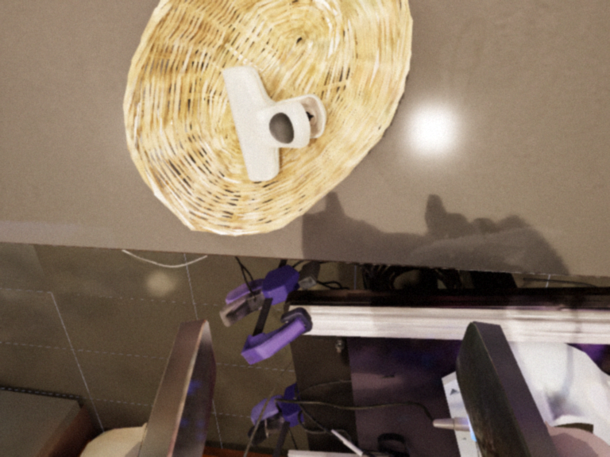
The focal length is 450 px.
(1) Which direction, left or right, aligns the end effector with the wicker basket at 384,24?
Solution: right
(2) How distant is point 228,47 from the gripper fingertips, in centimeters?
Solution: 27.2 cm
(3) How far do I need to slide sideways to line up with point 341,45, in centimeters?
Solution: right by 1.8 cm
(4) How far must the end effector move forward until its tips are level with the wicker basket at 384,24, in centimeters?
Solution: 21.4 cm
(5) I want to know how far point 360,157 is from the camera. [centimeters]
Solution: 30.1 cm
